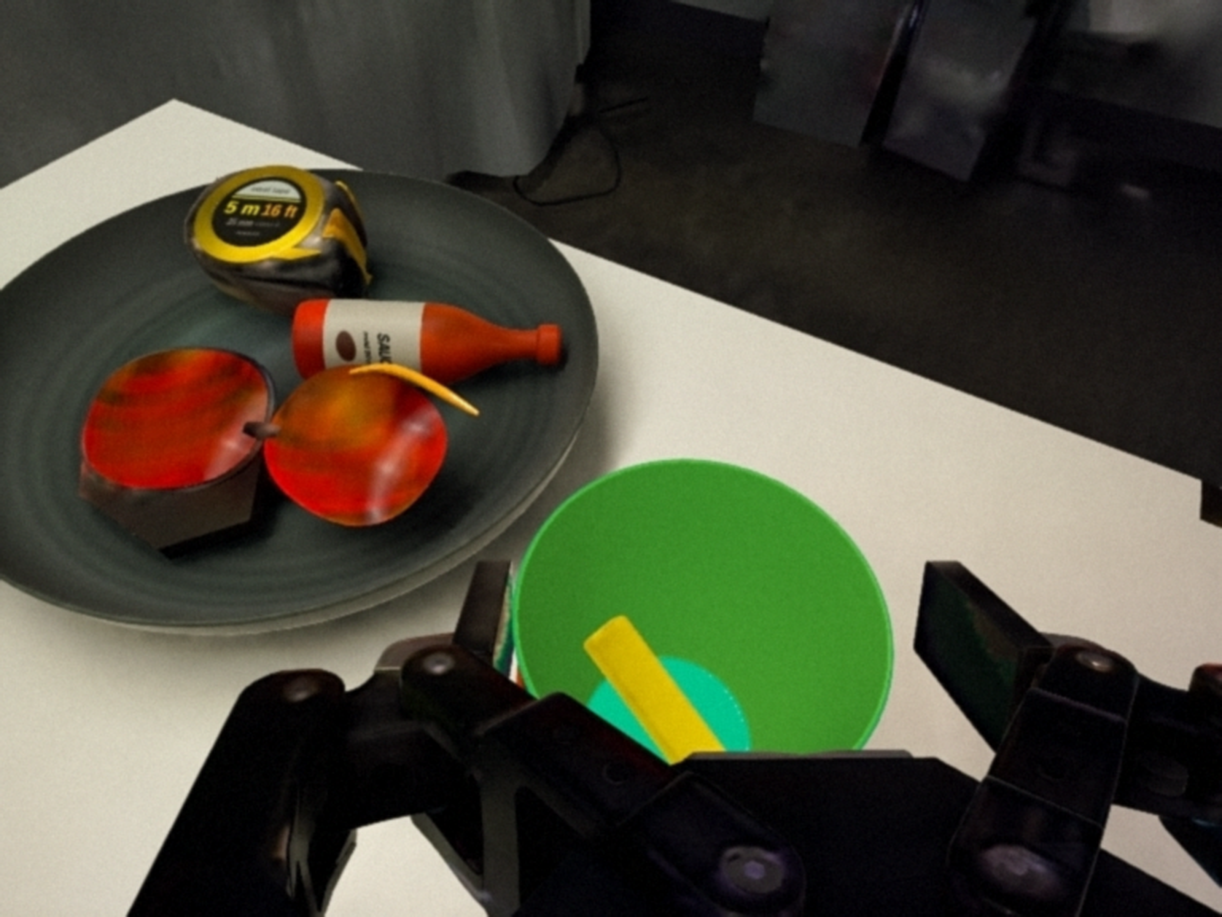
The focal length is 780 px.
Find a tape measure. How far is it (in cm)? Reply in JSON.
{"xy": [276, 257], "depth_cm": 32.7}
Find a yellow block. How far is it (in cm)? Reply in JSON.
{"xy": [654, 701], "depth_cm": 20.1}
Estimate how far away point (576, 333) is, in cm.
33.7
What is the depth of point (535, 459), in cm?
30.6
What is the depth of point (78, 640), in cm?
26.6
